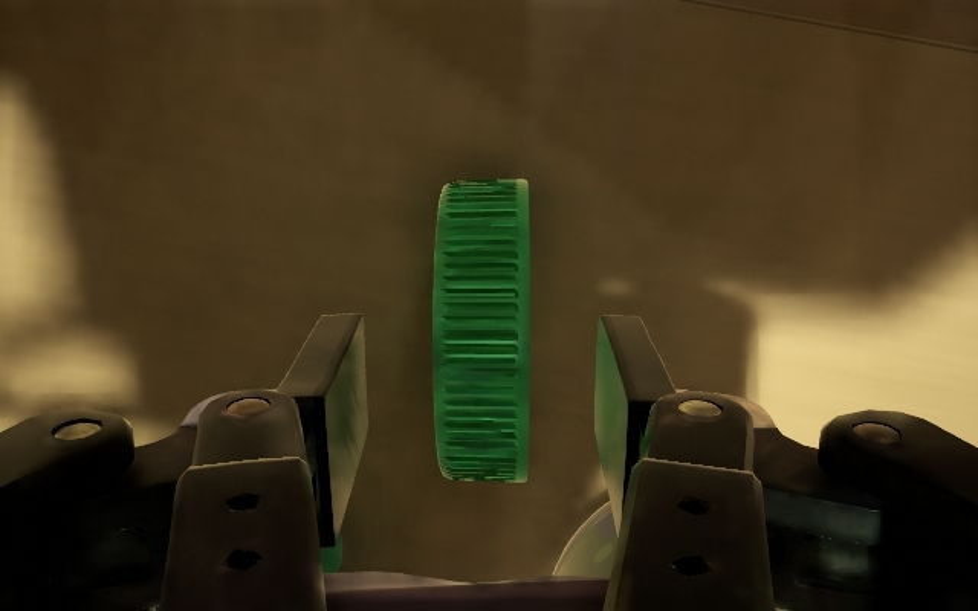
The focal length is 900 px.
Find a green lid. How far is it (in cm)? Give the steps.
Pixel: (486, 280)
Edges: (481, 180), (481, 481)
Apparent size = 481 - 180 = 301 px
True size ≈ 5.6 cm
Depth = focal length × true size / apparent size = 900 × 5.6 / 301 = 16.7 cm
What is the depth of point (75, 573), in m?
0.102
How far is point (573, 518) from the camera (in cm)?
22.8
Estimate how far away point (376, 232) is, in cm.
20.7
